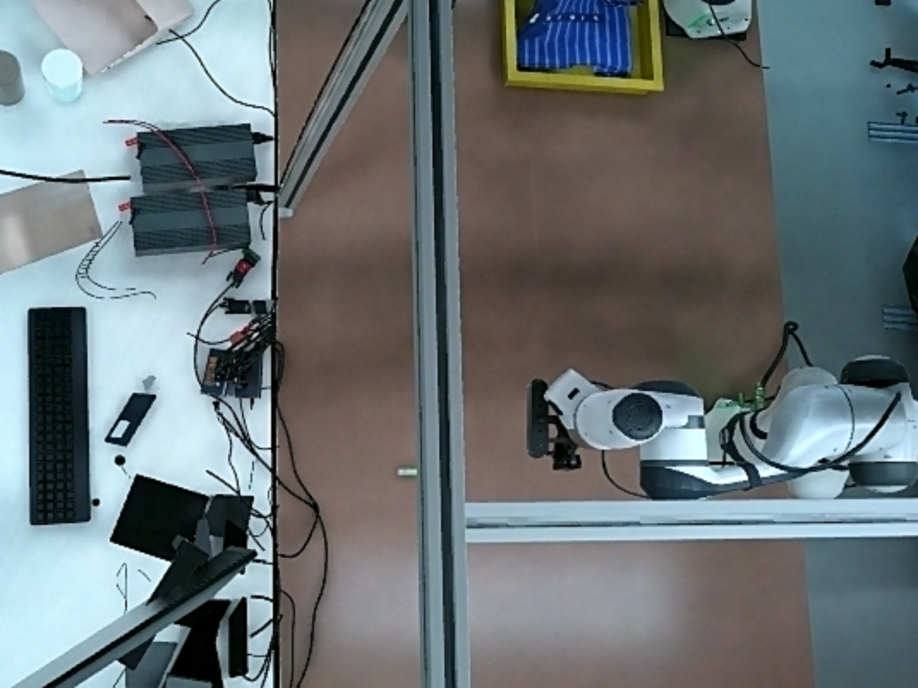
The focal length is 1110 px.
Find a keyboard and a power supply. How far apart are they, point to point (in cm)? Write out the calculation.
Keyboard: pixel (57, 455), depth ≈ 219.4 cm
Power supply: pixel (177, 218), depth ≈ 229.6 cm
Difference across the image ≈ 52.4 cm
Depth difference = 229.6 − 219.4 = 10.2 cm
Distance = √(difference across the image² + depth difference²) = √(52.4² + 10.2²) = 53.4 cm
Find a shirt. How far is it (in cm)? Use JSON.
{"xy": [549, 45], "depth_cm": 256.8}
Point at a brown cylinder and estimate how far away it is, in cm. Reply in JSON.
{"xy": [7, 79], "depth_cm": 221.4}
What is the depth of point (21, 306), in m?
2.259
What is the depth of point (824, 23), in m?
3.604
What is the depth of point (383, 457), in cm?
232.8
